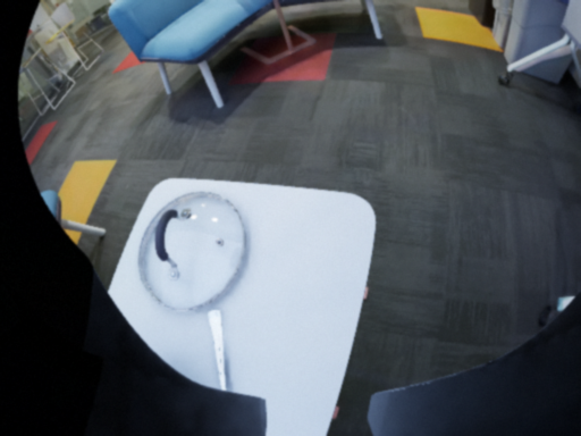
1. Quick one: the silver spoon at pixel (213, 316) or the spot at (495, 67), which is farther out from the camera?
Farther: the spot at (495, 67)
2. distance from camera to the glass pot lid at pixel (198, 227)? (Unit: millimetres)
336 mm.
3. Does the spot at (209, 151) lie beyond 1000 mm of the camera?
yep
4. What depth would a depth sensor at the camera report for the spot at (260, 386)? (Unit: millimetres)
Looks like 262 mm.
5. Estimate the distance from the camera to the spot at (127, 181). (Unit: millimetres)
The spot at (127, 181) sits about 1381 mm away.
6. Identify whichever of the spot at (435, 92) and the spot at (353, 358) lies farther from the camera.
That's the spot at (435, 92).
